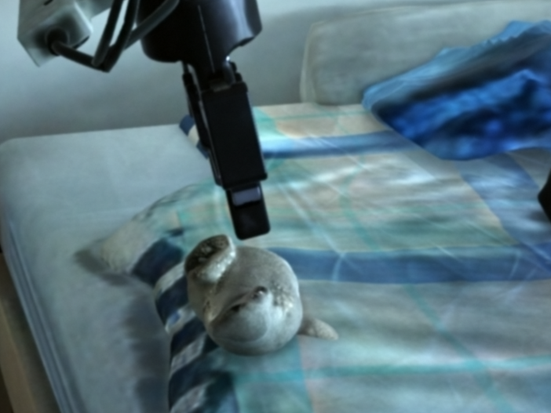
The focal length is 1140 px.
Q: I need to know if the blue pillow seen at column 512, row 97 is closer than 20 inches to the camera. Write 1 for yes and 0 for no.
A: 0
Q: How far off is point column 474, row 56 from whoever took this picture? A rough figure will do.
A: approximately 51 inches
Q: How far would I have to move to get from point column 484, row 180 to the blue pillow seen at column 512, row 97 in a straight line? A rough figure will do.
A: approximately 4 inches
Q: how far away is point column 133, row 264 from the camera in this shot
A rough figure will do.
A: approximately 37 inches
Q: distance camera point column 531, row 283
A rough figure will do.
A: approximately 34 inches
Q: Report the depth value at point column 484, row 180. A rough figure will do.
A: approximately 43 inches
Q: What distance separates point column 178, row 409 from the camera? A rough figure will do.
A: approximately 29 inches
